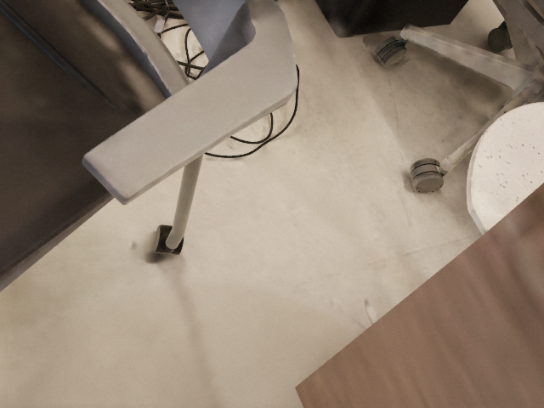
### Let me know the depth of the chair near 529,65.
Options: 163.4cm | 110.1cm
163.4cm

### Give me the depth of the point at 259,152.
Options: 147.5cm | 72.3cm | 35.4cm | 17.4cm
147.5cm

### In terms of distance from the camera, does the point at 122,362 exceed the point at 203,150?
Options: No | Yes
Yes

